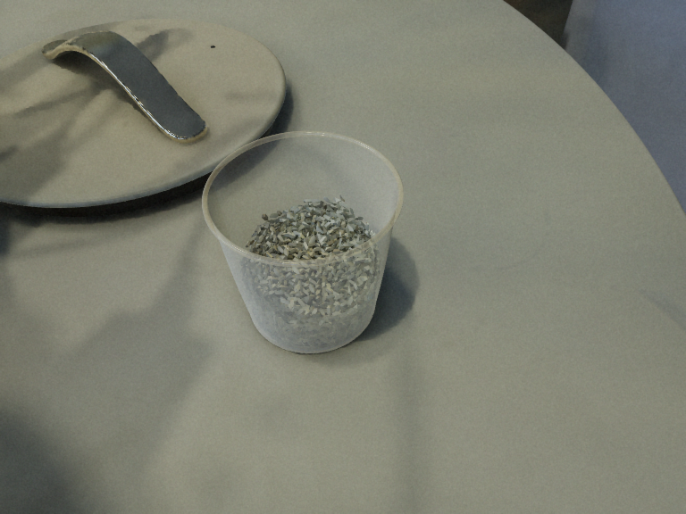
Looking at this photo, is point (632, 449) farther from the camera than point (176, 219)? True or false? false
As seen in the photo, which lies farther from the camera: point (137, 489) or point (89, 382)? point (89, 382)
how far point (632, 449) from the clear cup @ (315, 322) 4.7 inches
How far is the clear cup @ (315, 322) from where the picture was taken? 7.4 inches
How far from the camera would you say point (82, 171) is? 10.2 inches
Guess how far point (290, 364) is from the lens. 8.1 inches
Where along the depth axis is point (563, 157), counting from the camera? 11.5 inches
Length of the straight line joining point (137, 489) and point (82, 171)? 6.4 inches
